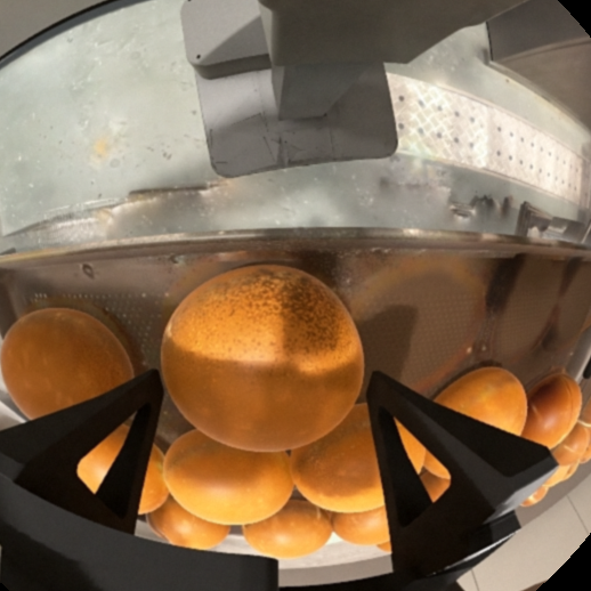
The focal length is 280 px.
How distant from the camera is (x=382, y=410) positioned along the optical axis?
9.8 centimetres

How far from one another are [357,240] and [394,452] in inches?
3.47

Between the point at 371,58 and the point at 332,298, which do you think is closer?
the point at 332,298

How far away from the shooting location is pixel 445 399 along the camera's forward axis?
6.91 inches

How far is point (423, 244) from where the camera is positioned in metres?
0.128

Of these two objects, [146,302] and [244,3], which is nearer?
[146,302]

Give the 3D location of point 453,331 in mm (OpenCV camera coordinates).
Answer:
(109, 25, 170)

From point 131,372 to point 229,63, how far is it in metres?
0.644

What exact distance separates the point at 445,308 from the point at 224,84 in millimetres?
706

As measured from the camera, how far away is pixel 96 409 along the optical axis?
0.197 feet

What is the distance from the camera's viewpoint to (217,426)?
10.0 cm

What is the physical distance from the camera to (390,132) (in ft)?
2.037

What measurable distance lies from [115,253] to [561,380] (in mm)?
401

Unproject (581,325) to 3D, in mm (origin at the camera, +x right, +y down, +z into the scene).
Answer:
(326, 38, 195)

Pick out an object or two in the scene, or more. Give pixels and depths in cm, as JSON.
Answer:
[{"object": "orange bun", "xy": [228, 379], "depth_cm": 9.2}]

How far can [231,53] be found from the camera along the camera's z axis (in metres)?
0.414

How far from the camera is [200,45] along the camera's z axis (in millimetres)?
392

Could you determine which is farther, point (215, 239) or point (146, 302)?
point (146, 302)
